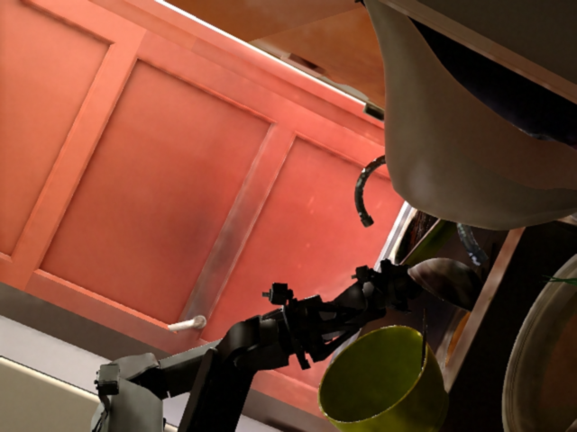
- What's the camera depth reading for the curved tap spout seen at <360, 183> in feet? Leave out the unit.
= 7.2
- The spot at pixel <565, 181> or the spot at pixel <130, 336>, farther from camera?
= spot at pixel <130, 336>
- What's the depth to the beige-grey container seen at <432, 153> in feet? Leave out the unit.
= 4.2
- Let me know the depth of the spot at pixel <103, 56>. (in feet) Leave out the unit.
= 10.4
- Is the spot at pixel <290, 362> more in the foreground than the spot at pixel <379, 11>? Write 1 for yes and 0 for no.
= 0
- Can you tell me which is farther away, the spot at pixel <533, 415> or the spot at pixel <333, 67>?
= spot at pixel <333, 67>
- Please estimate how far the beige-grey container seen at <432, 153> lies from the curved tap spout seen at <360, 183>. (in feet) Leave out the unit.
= 3.0
